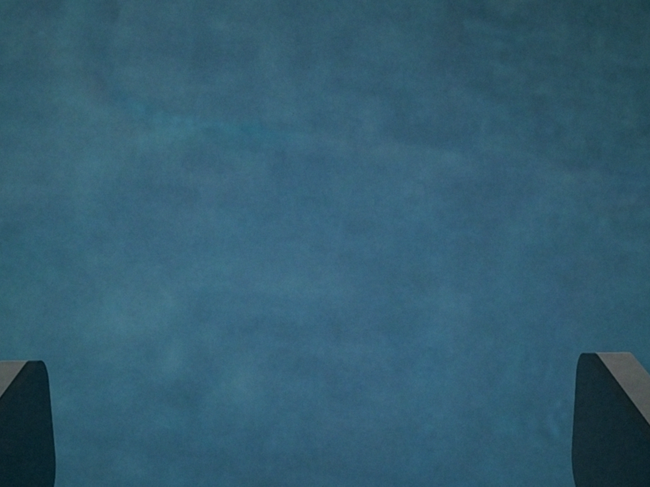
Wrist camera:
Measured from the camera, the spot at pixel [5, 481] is 13 centimetres away.
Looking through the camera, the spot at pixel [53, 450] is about 15 centimetres away.
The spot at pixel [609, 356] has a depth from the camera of 14 centimetres.
